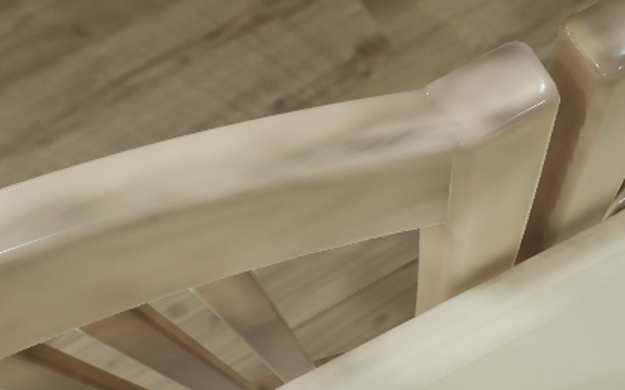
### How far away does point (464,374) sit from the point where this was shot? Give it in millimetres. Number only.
278

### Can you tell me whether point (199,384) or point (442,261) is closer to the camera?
point (442,261)

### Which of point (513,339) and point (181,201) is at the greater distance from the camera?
point (513,339)

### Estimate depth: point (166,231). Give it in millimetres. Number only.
204

